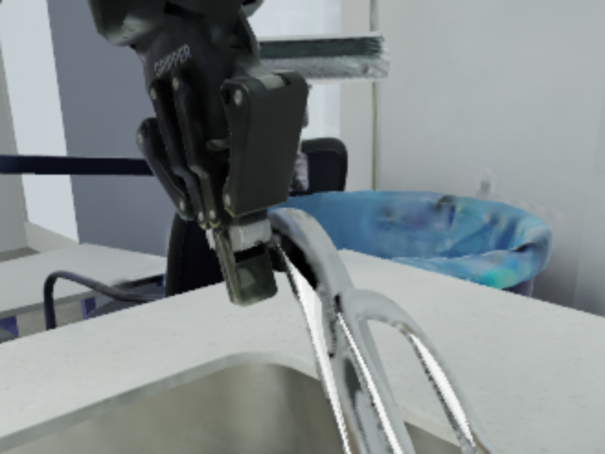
**Question:** How much further from the lens than the point at <15, 368> is the point at <8, 287>? Answer in a sentence.
**Answer:** Compared with the point at <15, 368>, the point at <8, 287> is farther from the lens by 1.43 m.

**Question:** How much further from the lens than the point at <377, 407> is the point at <534, 57>? Answer in a sentence.
**Answer:** Compared with the point at <377, 407>, the point at <534, 57> is farther from the lens by 1.05 m.

**Question:** How much further from the lens than the point at <236, 451> is the point at <344, 21>? Answer in a sentence.
**Answer:** Compared with the point at <236, 451>, the point at <344, 21> is farther from the lens by 1.01 m.

